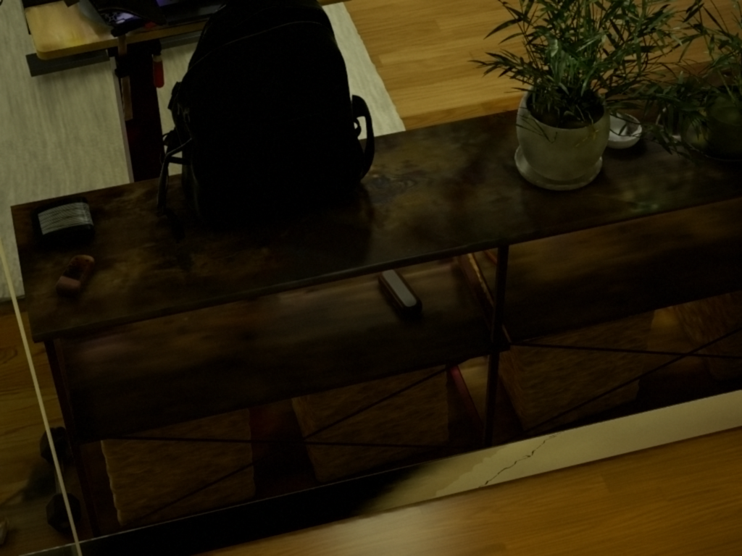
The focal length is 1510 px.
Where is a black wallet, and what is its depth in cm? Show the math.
Location: (64, 215)
Edge pixels: (31, 226), (90, 214)
Size in the image = sqrt((90 - 31)^2 + (226 - 214)^2) = 60 px
Physical size ≈ 11.1 cm
Depth = focal length * physical size / size in the image = 1510 * 11.1 / 60 = 279.4 cm
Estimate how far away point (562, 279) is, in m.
3.188
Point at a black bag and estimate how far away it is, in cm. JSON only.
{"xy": [254, 158], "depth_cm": 274.3}
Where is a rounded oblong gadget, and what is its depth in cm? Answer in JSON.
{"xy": [77, 276], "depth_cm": 275.9}
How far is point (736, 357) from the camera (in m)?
3.335
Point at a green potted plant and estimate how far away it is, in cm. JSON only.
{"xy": [574, 134], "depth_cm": 281.4}
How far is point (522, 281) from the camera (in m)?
3.186
